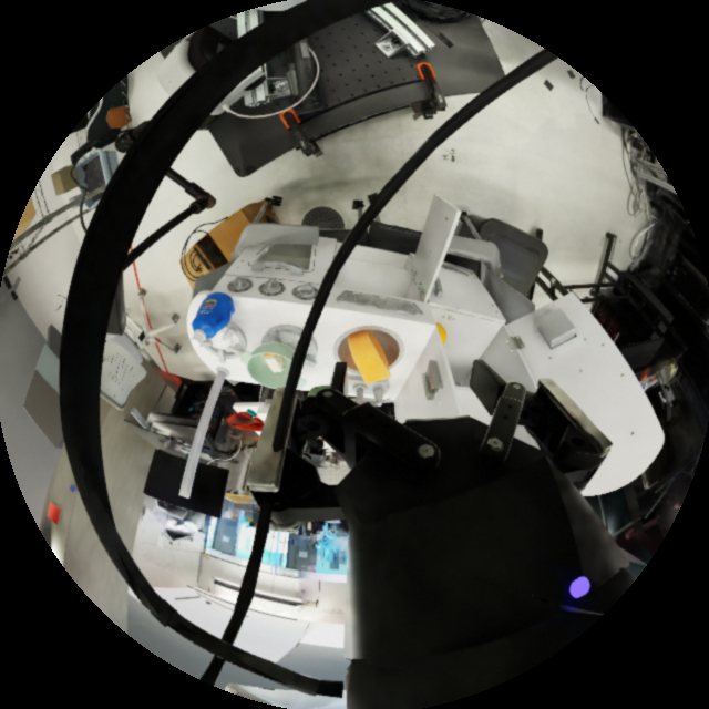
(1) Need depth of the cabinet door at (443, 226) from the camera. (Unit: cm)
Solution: 47.6 cm
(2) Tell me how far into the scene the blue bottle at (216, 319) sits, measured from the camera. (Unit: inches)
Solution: 15.9 in
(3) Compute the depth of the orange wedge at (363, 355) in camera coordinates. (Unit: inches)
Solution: 20.1 in
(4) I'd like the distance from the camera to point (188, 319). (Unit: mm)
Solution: 493 mm
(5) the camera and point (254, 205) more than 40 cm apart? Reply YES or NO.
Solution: YES
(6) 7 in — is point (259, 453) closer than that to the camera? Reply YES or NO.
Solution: YES
